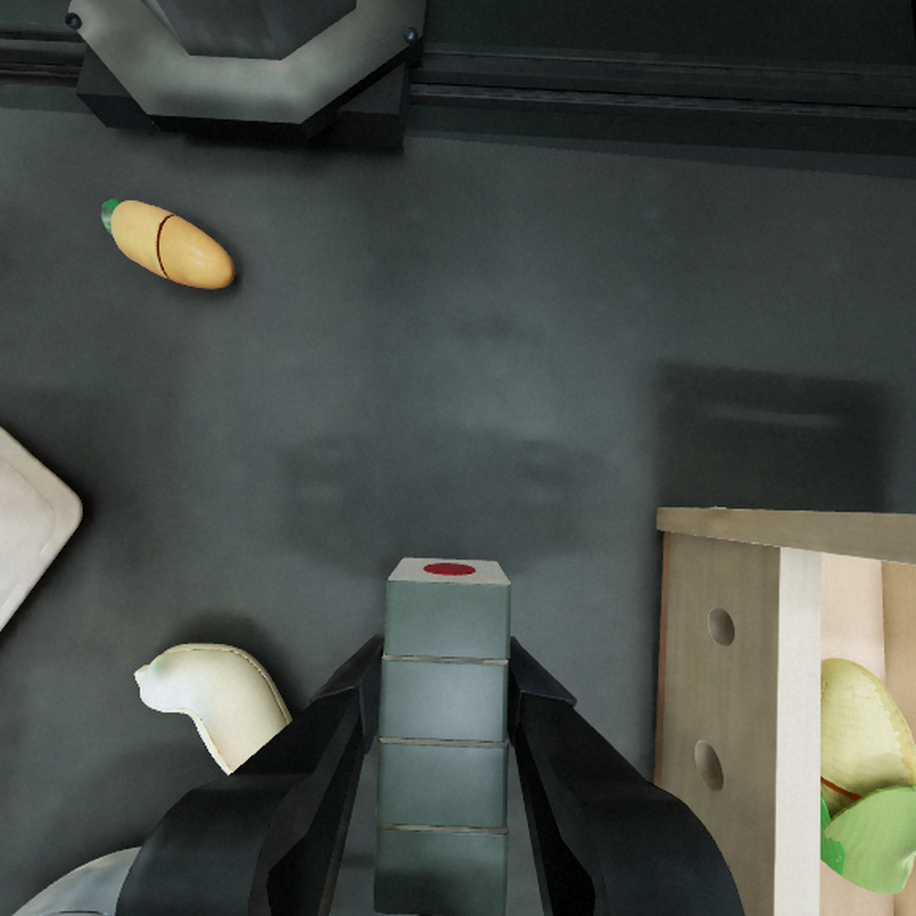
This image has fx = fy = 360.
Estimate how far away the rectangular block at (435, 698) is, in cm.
10.3
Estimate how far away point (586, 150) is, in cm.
22.5
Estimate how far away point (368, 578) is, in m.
0.19
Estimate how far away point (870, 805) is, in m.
0.13
